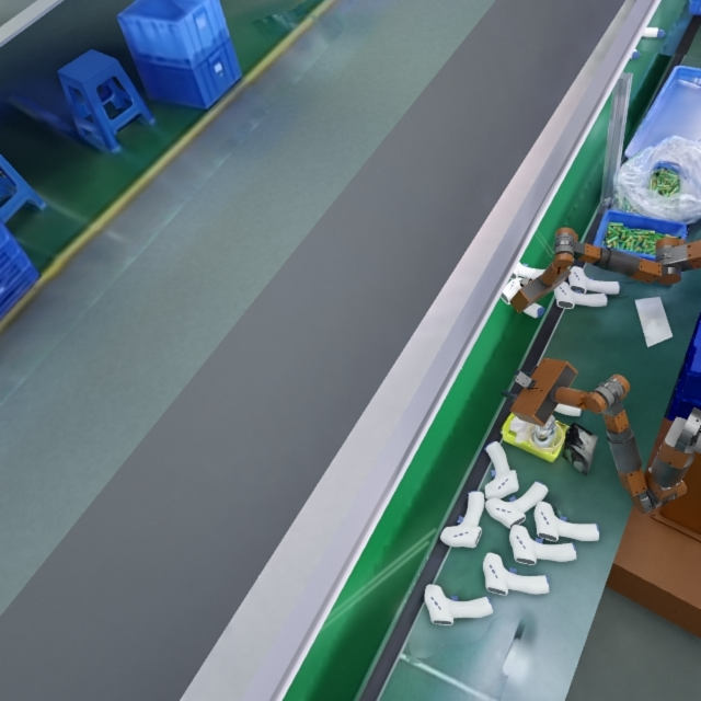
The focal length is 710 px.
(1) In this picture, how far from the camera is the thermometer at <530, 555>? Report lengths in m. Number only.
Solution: 1.66
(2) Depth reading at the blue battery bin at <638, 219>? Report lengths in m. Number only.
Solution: 2.21
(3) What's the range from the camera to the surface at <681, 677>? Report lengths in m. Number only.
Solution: 2.17
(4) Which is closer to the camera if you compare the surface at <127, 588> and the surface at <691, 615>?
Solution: surface at <127, 588>
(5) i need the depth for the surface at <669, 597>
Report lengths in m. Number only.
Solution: 2.10
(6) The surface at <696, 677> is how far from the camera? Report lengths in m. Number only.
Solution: 2.17
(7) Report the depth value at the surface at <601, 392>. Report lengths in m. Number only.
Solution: 1.52
